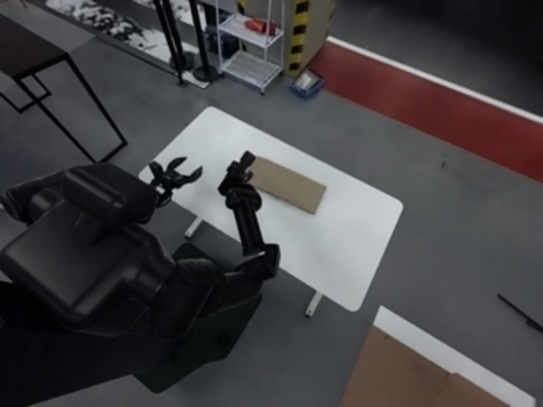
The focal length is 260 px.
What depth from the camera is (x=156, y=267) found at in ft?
1.719

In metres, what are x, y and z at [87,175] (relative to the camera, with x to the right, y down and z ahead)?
(-0.333, -0.050, 0.474)

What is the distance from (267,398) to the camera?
153.9 centimetres

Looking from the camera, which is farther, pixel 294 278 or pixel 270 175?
pixel 294 278

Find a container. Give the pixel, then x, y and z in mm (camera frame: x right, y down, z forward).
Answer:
[306, 91], at (364, -1161, 2699)

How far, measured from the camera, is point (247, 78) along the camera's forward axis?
2.717m

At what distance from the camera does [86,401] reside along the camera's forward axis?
150.5 cm

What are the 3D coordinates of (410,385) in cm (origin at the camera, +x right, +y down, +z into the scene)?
(84.4, 110.7, 159.0)

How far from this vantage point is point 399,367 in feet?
5.351

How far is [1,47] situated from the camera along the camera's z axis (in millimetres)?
1570

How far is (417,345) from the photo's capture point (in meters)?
1.694

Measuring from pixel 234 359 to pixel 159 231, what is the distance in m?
1.050

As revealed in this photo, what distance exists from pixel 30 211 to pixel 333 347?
1.696 m

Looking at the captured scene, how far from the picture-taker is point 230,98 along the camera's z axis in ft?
8.827

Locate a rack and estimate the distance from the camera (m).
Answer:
(247, 71), 2.767 m

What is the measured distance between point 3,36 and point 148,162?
43.93 inches

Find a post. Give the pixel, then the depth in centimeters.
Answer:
[199,37], 249.2 centimeters

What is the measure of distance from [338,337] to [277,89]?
237.6cm

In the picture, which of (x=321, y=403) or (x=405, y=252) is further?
(x=405, y=252)

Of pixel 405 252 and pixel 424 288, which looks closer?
pixel 424 288
